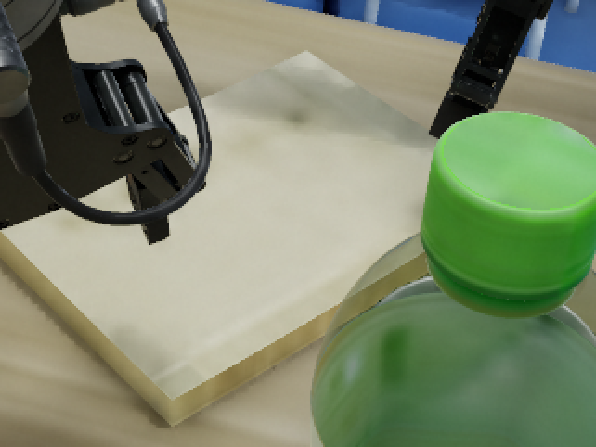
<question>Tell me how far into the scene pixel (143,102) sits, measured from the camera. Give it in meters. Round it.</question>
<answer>0.35 metres</answer>
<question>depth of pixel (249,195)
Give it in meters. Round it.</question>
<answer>0.50 metres</answer>
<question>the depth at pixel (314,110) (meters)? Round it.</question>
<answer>0.55 metres</answer>
